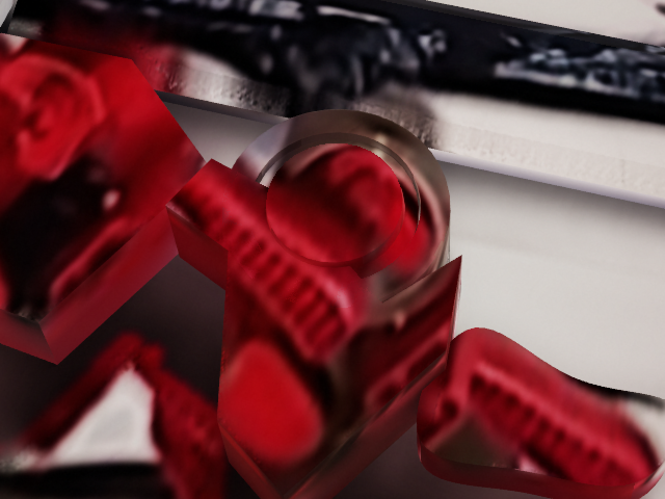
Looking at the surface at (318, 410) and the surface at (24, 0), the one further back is the surface at (24, 0).
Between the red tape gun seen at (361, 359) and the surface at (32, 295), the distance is 14.8 centimeters.
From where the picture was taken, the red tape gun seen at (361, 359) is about 74.8 centimeters away.
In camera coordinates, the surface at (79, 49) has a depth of 83.5 centimeters.
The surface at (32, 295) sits 77.5 centimeters from the camera.
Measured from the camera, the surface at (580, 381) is 76.0 centimeters away.
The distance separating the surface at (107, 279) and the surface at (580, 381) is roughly 21.4 centimeters.
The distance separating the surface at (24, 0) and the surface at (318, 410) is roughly 26.7 centimeters.
